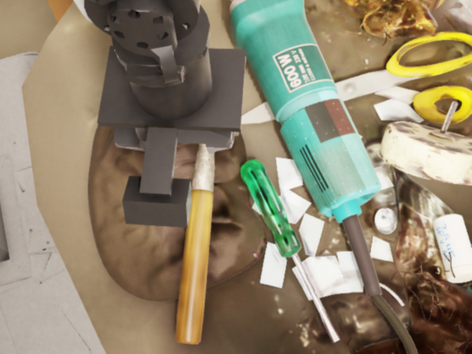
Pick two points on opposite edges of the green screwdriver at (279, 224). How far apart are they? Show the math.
Physical size ≈ 18.8 cm
Edge pixels: (247, 161), (337, 340)
Size in pixels = √((337 − 247)² + (340 − 161)²) = 200 px
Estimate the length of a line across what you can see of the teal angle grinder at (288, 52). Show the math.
Physical size ≈ 6.8 cm
Edge pixels: (251, 67), (316, 42)
Size in pixels = √((316 − 251)² + (67 − 42)²) = 70 px
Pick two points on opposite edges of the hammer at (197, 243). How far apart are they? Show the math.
Physical size ≈ 2.3 cm
Edge pixels: (184, 242), (208, 245)
Size in pixels = √((208 − 184)² + (245 − 242)²) = 24 px
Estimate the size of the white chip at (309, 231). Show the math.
Physical size ≈ 3.4 cm
Edge pixels: (305, 249), (314, 217)
Size in pixels = √((314 − 305)² + (249 − 217)²) = 33 px
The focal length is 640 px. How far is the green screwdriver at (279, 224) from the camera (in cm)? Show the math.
Distance from the camera = focal length × physical size / size in pixels = 640 × 18.8 / 200 = 60.2 cm
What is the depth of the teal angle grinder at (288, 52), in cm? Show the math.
Distance from the camera = focal length × physical size / size in pixels = 640 × 6.8 / 70 = 62.2 cm
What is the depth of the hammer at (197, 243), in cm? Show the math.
Distance from the camera = focal length × physical size / size in pixels = 640 × 2.3 / 24 = 61.3 cm
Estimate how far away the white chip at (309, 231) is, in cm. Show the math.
Distance from the camera = focal length × physical size / size in pixels = 640 × 3.4 / 33 = 65.9 cm
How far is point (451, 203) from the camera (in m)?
0.62
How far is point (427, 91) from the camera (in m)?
0.65
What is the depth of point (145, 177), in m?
0.42
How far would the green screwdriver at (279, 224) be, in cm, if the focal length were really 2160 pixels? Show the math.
Distance from the camera = focal length × physical size / size in pixels = 2160 × 18.8 / 200 = 203.0 cm
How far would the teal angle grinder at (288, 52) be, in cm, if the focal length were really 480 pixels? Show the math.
Distance from the camera = focal length × physical size / size in pixels = 480 × 6.8 / 70 = 46.6 cm
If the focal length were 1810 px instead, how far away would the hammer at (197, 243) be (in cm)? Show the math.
Distance from the camera = focal length × physical size / size in pixels = 1810 × 2.3 / 24 = 173.5 cm
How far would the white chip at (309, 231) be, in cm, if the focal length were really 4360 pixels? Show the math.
Distance from the camera = focal length × physical size / size in pixels = 4360 × 3.4 / 33 = 449.2 cm
